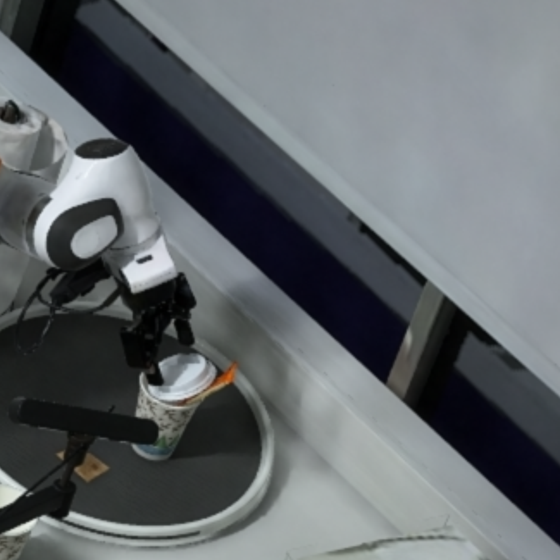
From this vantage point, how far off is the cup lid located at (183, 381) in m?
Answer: about 3.91m
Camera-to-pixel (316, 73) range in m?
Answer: about 4.04m
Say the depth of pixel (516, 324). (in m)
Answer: about 3.91m
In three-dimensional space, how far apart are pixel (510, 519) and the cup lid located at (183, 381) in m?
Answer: about 0.49m
